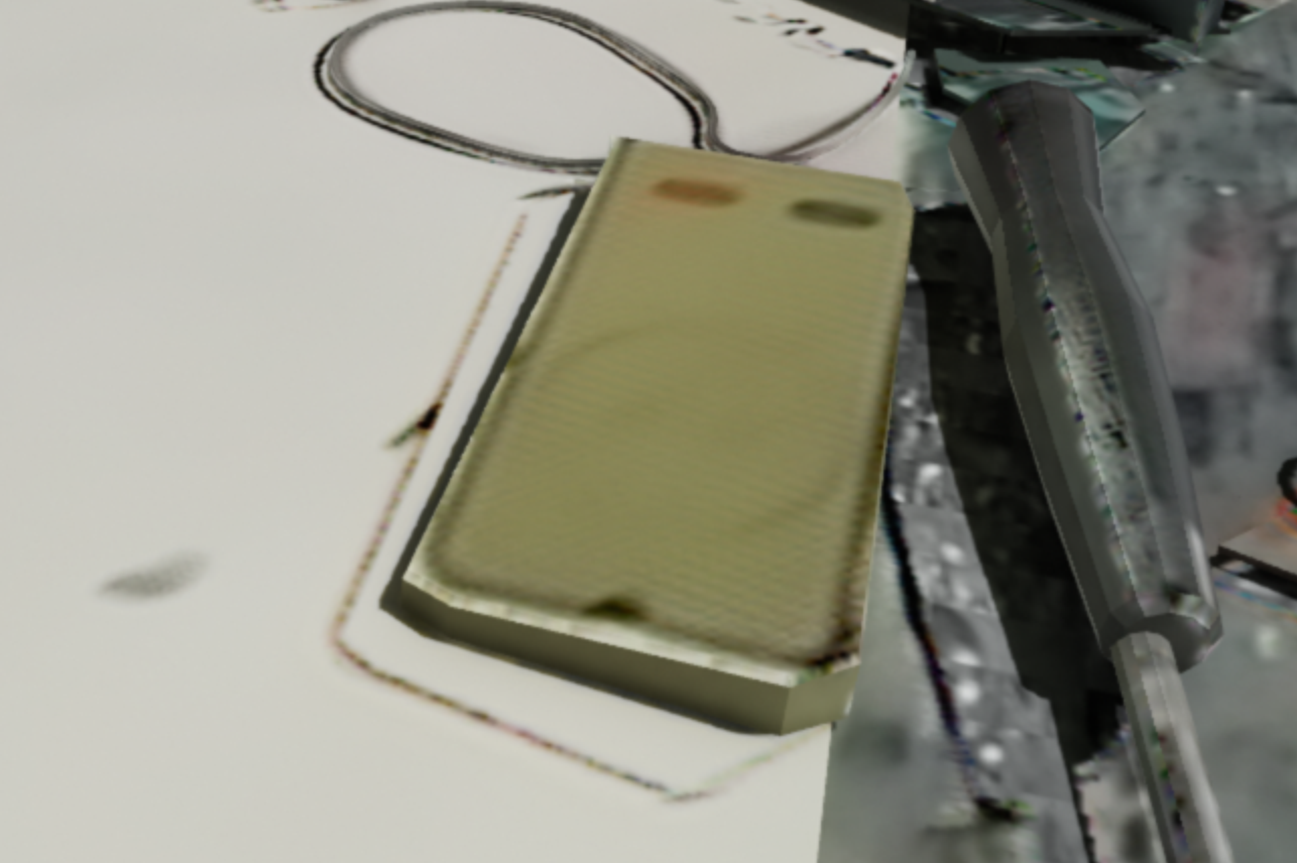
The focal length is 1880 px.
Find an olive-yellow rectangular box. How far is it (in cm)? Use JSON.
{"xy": [751, 410], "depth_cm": 33.5}
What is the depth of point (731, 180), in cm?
39.8
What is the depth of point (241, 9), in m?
0.490
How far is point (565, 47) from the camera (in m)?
0.477
